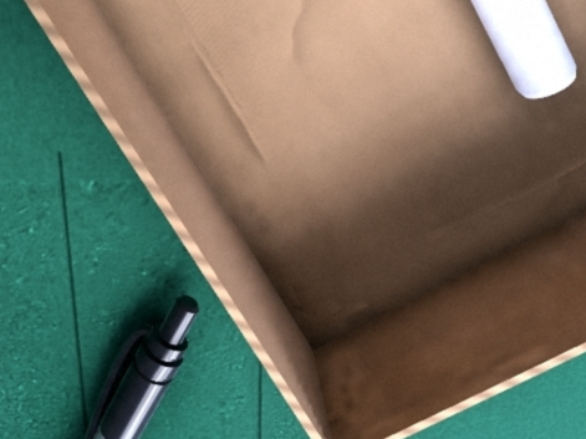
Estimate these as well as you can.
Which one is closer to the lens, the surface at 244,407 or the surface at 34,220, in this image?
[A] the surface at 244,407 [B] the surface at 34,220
[B] the surface at 34,220
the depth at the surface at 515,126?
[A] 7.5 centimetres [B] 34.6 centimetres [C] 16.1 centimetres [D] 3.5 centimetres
[C] 16.1 centimetres
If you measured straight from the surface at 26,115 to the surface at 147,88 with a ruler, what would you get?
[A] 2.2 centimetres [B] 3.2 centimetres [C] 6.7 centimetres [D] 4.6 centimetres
[B] 3.2 centimetres
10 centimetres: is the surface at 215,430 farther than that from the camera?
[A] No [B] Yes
[B] Yes
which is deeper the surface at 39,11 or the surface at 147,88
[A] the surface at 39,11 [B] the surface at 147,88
[B] the surface at 147,88
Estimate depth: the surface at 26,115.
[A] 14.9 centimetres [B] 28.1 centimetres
[A] 14.9 centimetres
